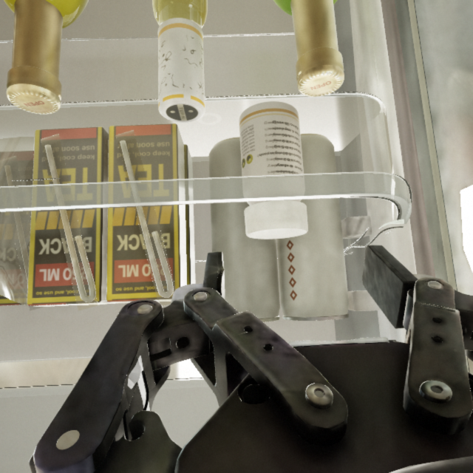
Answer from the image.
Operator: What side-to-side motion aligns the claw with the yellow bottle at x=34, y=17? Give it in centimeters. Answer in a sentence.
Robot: The lateral offset of the yellow bottle at x=34, y=17 from the gripper fingertips is 14.8cm to the left.
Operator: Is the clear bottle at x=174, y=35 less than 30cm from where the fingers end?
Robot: yes
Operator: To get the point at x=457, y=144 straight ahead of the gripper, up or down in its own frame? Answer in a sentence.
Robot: In the gripper's frame, pointing straight at the point at x=457, y=144 requires the gripper to move up.
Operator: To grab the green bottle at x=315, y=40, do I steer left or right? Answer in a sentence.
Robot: Relative to my fingers, the green bottle at x=315, y=40 is on my right.
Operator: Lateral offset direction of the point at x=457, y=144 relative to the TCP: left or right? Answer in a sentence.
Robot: Relative to the gripper, the point at x=457, y=144 is on the right.
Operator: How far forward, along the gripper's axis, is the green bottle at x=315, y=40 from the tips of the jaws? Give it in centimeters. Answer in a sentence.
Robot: In the gripper's forward direction, the gap from the tips to the green bottle at x=315, y=40 measures 8.0cm.
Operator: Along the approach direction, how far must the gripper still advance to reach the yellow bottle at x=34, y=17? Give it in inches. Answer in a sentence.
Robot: The gripper's remaining advance to be level with the yellow bottle at x=34, y=17 is 3.7in.
